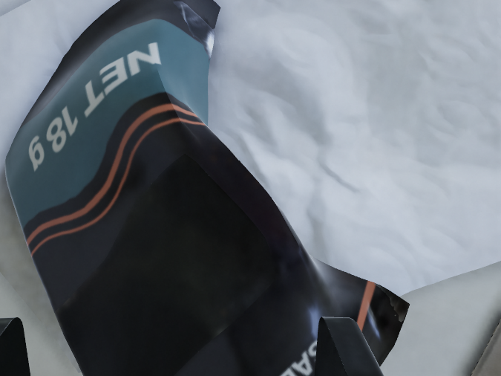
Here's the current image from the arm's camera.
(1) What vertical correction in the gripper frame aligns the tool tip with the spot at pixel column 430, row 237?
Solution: 2.5 cm down
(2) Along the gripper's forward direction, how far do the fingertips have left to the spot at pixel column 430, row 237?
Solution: 10.9 cm
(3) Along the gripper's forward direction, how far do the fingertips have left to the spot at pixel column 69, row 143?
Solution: 8.0 cm
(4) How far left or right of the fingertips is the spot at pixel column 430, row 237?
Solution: 10.4 cm right
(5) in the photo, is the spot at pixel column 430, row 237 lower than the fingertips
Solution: no
